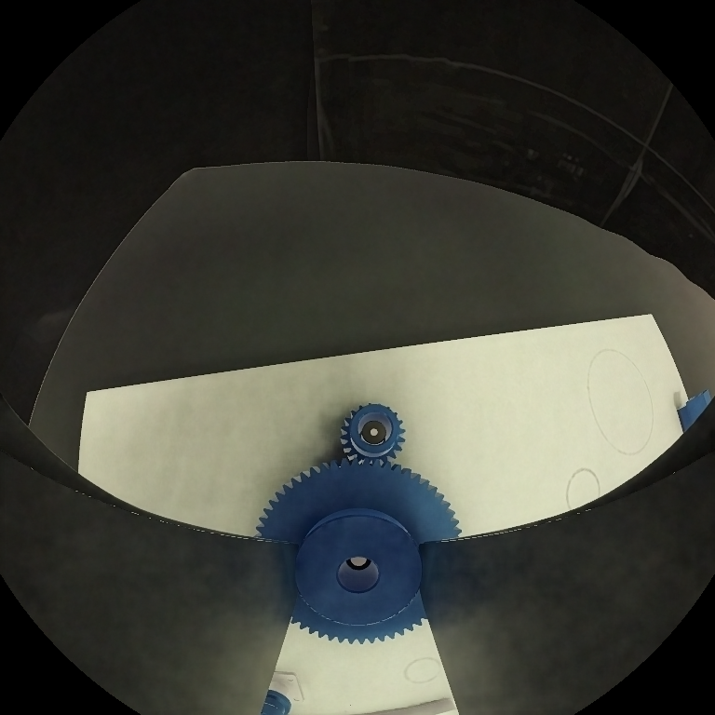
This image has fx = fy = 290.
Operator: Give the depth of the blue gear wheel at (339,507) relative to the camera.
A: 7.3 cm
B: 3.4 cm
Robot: A
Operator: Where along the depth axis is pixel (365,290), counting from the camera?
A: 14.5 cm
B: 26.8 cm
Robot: A
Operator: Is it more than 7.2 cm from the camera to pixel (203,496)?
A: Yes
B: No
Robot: A
